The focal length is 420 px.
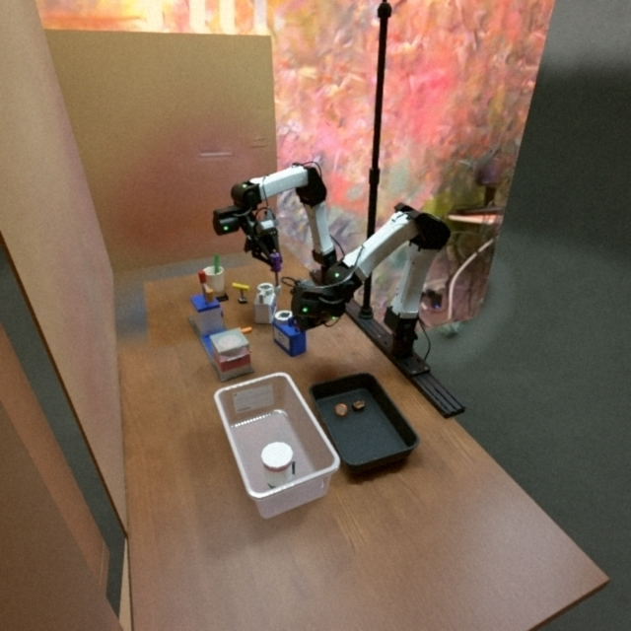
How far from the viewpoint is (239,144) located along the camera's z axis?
1.700 m

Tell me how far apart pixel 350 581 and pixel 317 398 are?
0.444 m

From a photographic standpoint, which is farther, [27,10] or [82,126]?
[82,126]

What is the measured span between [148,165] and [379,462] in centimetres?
137.8

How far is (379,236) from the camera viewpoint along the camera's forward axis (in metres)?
0.986

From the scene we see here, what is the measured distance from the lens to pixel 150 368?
3.973ft

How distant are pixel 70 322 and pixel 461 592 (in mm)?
808

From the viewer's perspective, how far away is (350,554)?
756 millimetres

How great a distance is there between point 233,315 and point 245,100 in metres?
0.856

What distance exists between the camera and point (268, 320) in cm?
139.7

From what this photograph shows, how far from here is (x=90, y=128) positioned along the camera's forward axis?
1475 mm

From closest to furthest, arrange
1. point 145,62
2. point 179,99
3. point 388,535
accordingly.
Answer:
point 388,535 → point 145,62 → point 179,99

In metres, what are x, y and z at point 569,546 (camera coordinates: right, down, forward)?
(0.465, 0.424, 0.767)

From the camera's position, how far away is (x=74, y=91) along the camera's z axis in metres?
1.408

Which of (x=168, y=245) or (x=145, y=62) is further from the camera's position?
(x=168, y=245)

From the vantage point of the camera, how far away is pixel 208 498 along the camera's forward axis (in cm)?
85.3

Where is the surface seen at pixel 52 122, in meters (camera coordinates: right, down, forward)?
(-0.660, -0.484, 1.051)
